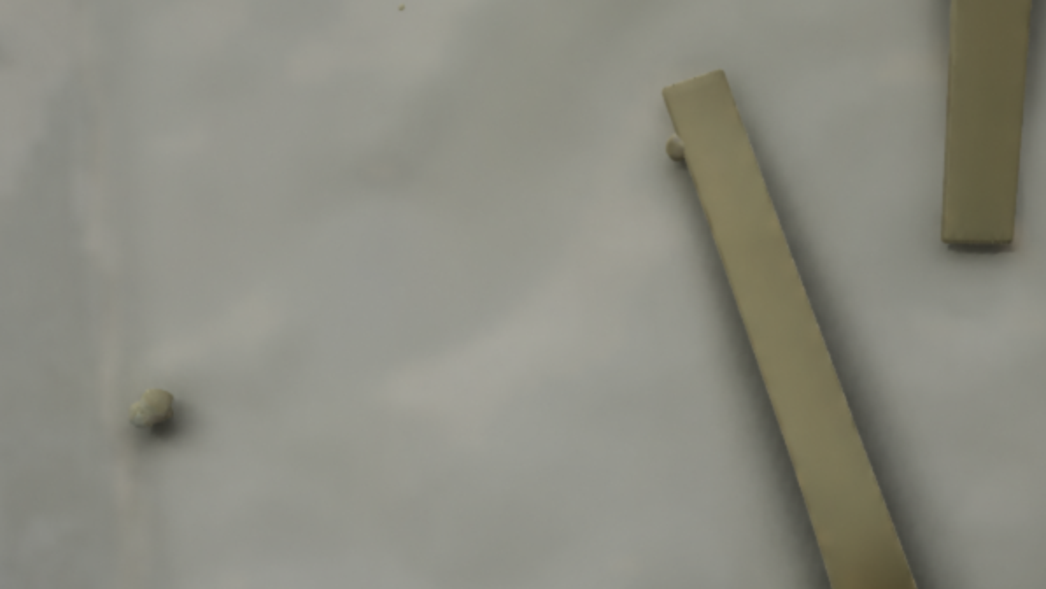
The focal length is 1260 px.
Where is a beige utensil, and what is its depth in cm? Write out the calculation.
Position in the image: (976, 151)
Edges: (948, 65), (1026, 70)
Apparent size = √((1026 - 948)² + (70 - 65)²) = 78 px
Physical size ≈ 1.1 cm
Depth = focal length · physical size / apparent size = 1260 · 1.1 / 78 = 17.8 cm
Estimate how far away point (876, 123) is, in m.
0.20
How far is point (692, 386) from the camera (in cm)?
20.5
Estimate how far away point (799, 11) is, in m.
0.20
